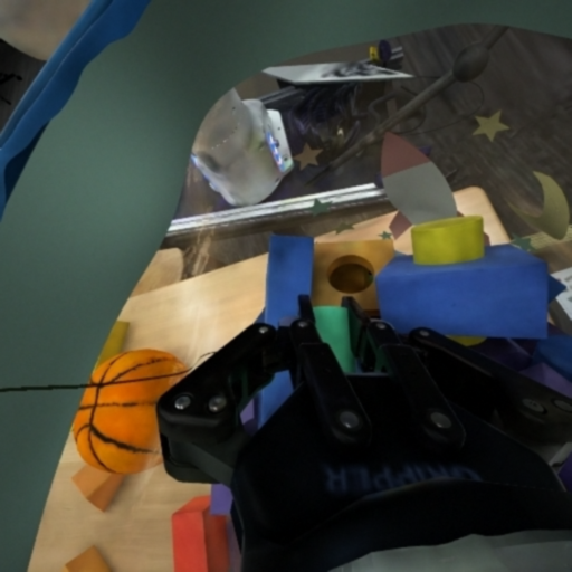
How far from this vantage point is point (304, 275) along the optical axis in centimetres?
20.2

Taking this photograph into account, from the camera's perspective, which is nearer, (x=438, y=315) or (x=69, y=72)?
(x=69, y=72)

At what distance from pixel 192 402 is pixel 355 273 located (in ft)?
0.693

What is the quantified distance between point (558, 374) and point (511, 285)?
6.1cm

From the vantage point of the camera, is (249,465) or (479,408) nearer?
(249,465)

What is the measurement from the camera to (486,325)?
0.430ft

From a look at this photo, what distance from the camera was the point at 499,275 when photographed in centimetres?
12.3

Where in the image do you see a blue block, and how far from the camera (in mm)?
[502, 298], 125 mm

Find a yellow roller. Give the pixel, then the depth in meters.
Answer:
(451, 241), 0.144 meters

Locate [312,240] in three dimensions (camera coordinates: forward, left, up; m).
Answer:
(0.201, -0.021, 0.035)

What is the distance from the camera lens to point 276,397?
0.203m

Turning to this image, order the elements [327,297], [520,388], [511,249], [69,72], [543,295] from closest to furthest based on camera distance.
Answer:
[69,72] → [520,388] → [543,295] → [511,249] → [327,297]

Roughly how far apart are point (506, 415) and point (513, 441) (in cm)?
1.4

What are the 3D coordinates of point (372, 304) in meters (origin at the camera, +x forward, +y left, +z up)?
(0.207, -0.070, -0.015)

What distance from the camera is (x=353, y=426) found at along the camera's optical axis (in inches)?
2.56

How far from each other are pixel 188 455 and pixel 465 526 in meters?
0.070

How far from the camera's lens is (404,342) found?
0.121 meters

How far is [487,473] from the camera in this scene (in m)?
0.062

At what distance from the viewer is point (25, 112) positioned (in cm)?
5.9
